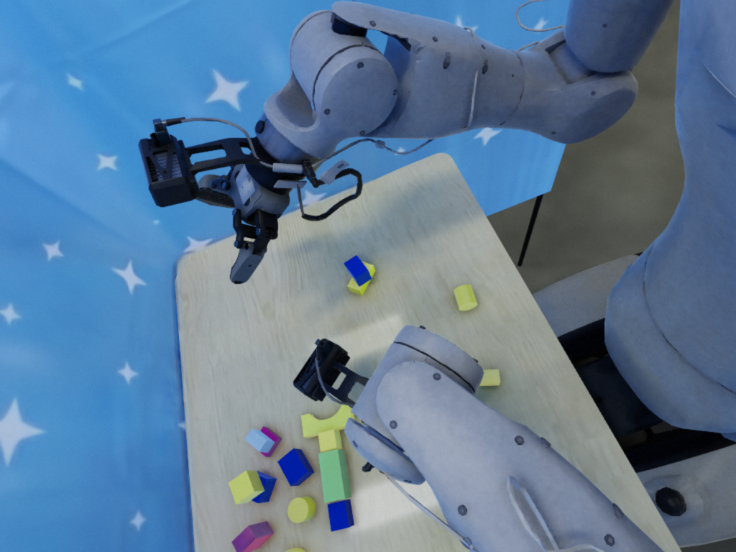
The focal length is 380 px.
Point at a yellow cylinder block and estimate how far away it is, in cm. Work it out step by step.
Pixel: (297, 508)
Edge pixels: (287, 509), (315, 509)
Size in the image = 315 - 287 = 28 px
True size ≈ 3.8 cm
Distance from the camera = focal length × true size / size in the image = 380 × 3.8 / 28 = 51.6 cm
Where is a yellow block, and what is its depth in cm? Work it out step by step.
Pixel: (252, 487)
Edge pixels: (232, 492), (260, 480)
Size in the image = √((260 - 232)² + (492 - 480)²) = 30 px
True size ≈ 3.9 cm
Distance from the camera = focal length × true size / size in the image = 380 × 3.9 / 30 = 49.4 cm
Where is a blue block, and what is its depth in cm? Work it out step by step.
Pixel: (292, 463)
Edge pixels: (287, 453), (303, 481)
Size in the image = √((303 - 287)² + (481 - 453)²) = 32 px
True size ≈ 4.6 cm
Distance from the camera = focal length × true size / size in the image = 380 × 4.6 / 32 = 54.6 cm
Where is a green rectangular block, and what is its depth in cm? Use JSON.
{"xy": [338, 473], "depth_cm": 50.3}
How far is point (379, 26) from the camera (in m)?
0.32
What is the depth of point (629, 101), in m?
0.45
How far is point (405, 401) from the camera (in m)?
0.25
